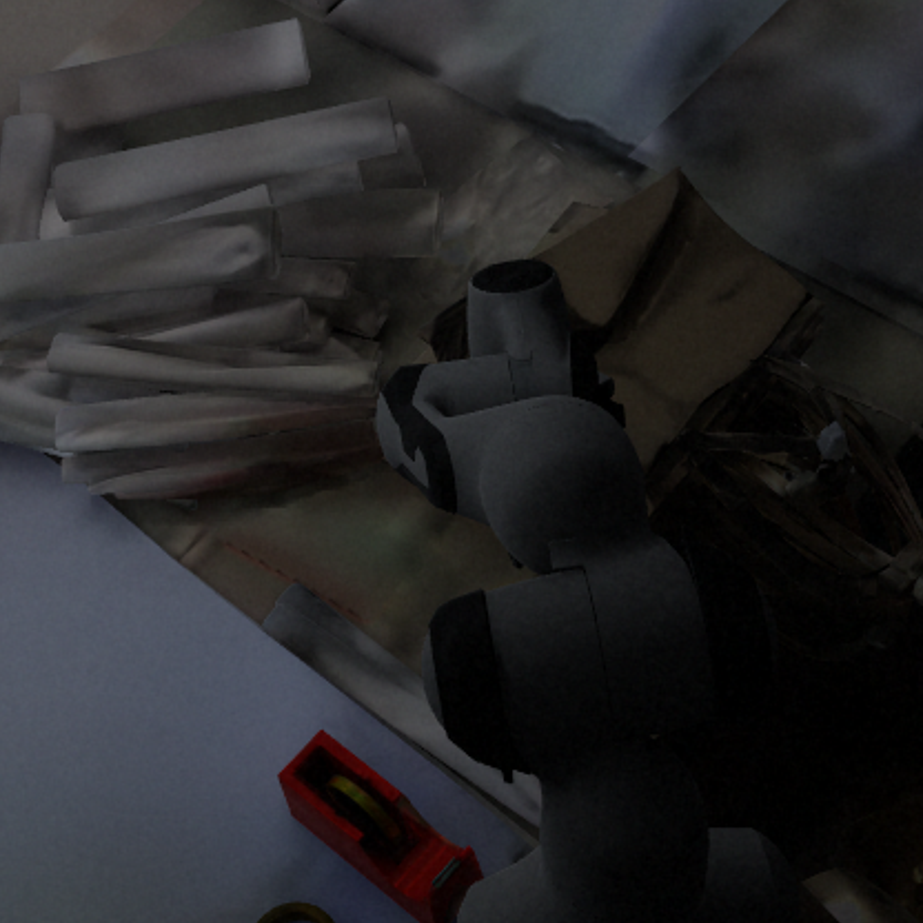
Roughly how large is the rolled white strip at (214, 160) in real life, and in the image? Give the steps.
Actual span ≈ 40.3 cm
Edges: (55, 194), (394, 123)
Span in the image = √((394 - 55)² + (194 - 123)²) = 346 px
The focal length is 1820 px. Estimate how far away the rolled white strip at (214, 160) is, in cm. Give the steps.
Distance from the camera = focal length · actual span / span in the image = 1820 · 40.3 / 346 = 212.0 cm
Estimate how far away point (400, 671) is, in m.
1.893
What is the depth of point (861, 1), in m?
2.277
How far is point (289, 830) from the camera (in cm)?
182.2
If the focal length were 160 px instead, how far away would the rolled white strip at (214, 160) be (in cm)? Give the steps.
Distance from the camera = focal length · actual span / span in the image = 160 · 40.3 / 346 = 18.6 cm
